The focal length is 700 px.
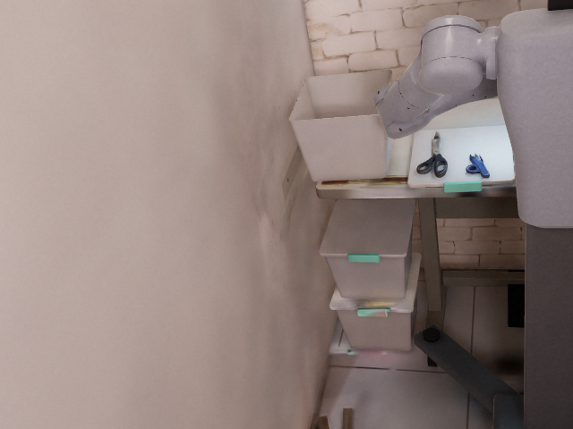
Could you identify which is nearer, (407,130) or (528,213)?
(528,213)

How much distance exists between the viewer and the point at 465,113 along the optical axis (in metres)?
2.154

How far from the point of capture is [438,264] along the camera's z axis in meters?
2.367

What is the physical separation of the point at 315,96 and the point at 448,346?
0.879 meters

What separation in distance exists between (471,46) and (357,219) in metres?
1.069

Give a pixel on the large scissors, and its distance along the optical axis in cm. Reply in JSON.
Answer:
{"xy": [437, 147], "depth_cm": 198.3}

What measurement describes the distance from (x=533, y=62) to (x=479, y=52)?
0.100 m

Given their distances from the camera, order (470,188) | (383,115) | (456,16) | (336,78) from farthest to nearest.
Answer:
(336,78), (470,188), (383,115), (456,16)

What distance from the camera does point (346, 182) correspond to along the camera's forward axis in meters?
1.958

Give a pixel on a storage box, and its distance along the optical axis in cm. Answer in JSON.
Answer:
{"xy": [343, 109], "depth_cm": 209.4}

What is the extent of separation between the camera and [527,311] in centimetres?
157.5

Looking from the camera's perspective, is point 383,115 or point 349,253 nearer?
point 383,115

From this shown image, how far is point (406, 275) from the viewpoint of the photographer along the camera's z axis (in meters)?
2.271

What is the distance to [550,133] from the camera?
1.291 metres

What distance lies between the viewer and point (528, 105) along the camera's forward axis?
1267mm

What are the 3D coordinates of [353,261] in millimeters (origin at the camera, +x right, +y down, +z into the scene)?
(204, 144, 2150)

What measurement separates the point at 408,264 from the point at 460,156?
0.502 m

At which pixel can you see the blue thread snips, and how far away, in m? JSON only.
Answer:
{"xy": [483, 172], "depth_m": 1.834}

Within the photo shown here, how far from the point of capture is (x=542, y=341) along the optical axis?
161.4cm

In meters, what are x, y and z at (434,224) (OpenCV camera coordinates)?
(0.479, 0.033, 2.273)
